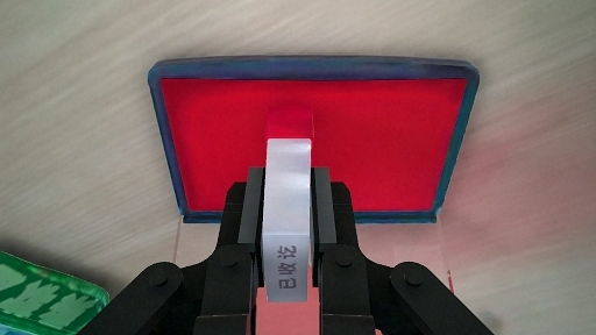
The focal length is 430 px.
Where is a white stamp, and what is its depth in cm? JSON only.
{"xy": [286, 263], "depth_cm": 12.9}
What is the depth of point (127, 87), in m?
0.173
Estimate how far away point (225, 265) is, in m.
0.117
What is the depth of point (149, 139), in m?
0.189
